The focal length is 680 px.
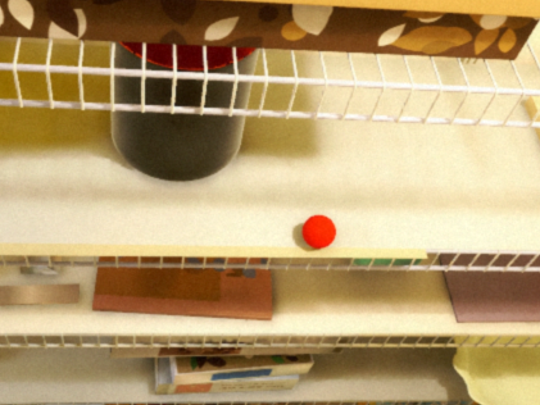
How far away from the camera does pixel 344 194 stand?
0.856 m

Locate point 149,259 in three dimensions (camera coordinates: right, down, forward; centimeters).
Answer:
(-18.3, 8.6, 103.3)

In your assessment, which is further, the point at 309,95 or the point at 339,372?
the point at 339,372

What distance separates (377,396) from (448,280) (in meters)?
0.308

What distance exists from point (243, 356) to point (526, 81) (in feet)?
2.083

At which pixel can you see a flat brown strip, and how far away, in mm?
(1, 296), 964 mm

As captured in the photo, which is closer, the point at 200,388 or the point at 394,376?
the point at 200,388

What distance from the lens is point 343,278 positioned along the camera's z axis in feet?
3.564

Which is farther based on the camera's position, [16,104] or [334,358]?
[334,358]

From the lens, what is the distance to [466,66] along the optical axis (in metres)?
1.033

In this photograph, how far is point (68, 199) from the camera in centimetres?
78.4

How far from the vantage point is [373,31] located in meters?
0.576

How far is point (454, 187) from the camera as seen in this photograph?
89.1 cm

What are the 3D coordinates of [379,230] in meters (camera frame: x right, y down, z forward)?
(0.131, 0.033, 0.833)

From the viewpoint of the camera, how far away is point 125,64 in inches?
27.31

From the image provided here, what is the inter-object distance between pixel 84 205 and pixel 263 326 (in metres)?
0.358

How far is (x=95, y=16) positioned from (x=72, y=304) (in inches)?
22.00

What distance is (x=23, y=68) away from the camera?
0.529 meters
